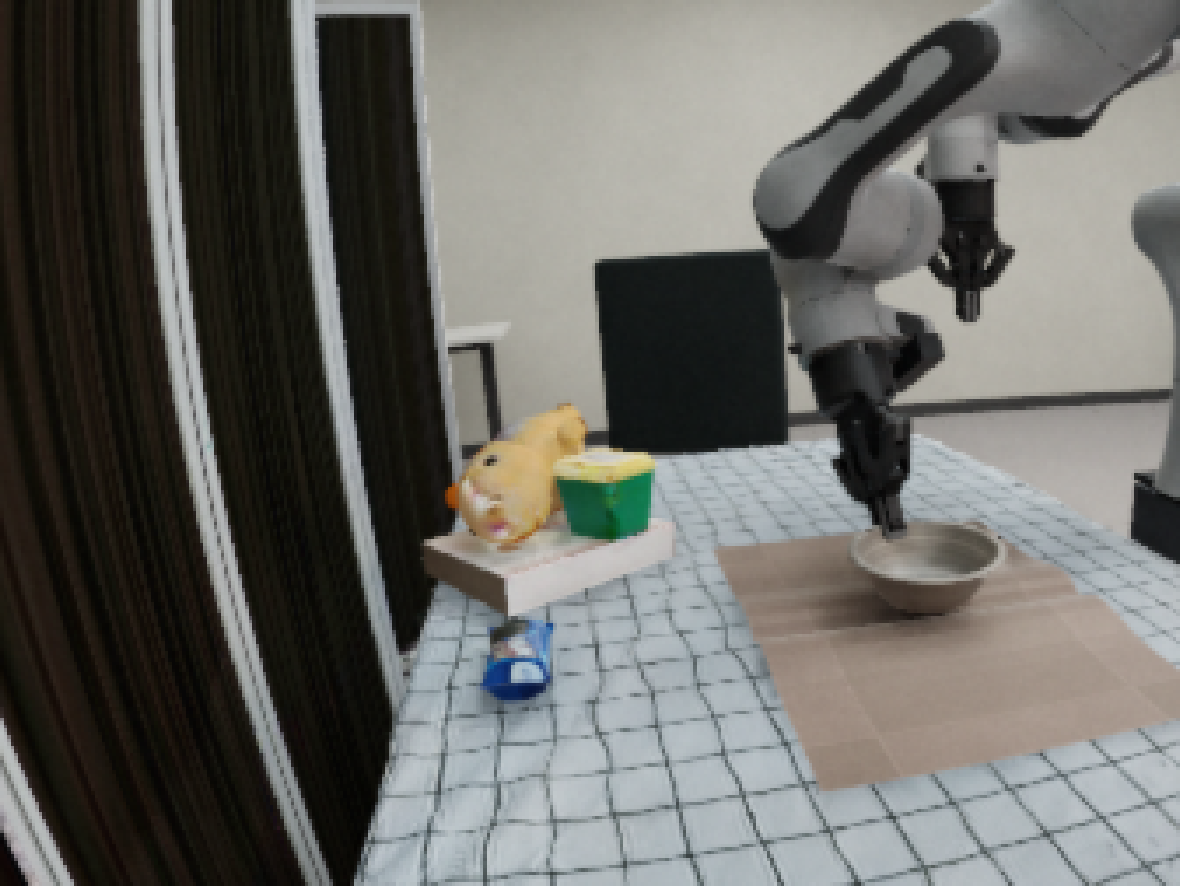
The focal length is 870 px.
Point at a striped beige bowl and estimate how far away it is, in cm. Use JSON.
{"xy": [894, 565], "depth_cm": 74.9}
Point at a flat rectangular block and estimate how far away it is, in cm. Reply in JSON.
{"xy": [505, 583], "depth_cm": 76.3}
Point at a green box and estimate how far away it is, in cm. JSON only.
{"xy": [625, 506], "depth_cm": 82.7}
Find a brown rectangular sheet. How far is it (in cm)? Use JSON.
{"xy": [828, 639], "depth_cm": 66.5}
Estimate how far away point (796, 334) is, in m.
0.775
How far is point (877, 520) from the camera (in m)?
0.759
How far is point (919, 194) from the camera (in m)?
0.690
